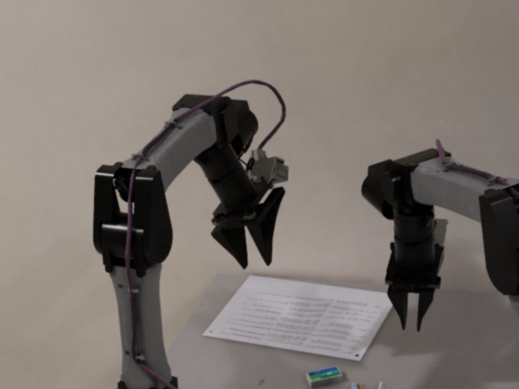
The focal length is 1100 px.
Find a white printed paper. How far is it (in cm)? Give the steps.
Position in the image: (312, 308)
Endpoints: (228, 303), (379, 328)
Span in the image = √((379 − 228)² + (328 − 303)²) = 153 px
True span ≈ 28.8 cm
Distance from the camera = focal length × true span / span in the image = 1100 × 28.8 / 153 = 207.1 cm
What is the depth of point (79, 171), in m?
2.13
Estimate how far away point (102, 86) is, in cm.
200.3
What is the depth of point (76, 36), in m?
1.97
